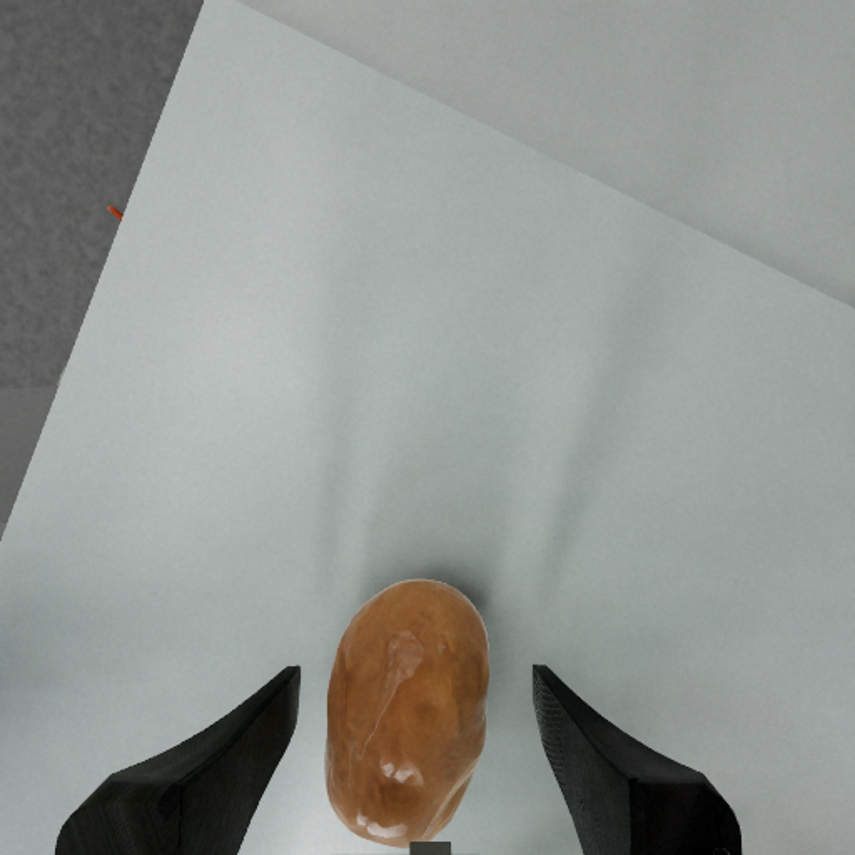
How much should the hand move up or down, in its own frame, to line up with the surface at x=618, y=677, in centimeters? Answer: down by 1.1
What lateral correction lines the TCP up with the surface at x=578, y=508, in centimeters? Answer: right by 8.0
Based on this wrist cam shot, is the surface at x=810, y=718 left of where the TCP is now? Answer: no
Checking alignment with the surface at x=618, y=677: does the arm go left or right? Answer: right
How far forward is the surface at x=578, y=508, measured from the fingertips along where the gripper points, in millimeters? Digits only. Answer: 12
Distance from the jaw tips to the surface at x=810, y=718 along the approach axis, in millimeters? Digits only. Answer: 25
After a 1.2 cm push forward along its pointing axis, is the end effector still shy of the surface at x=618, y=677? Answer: yes
